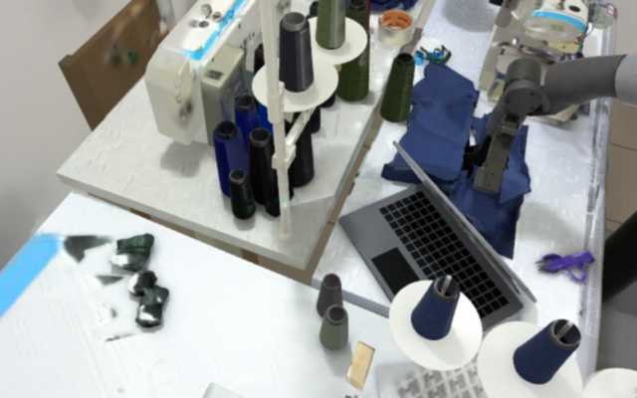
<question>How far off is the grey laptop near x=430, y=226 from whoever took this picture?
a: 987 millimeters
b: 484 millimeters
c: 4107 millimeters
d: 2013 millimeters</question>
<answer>a</answer>
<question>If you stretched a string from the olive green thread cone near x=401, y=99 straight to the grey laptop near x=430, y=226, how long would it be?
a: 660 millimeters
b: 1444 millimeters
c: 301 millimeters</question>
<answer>c</answer>
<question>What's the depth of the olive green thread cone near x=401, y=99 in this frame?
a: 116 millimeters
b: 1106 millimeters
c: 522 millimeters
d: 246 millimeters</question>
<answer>b</answer>
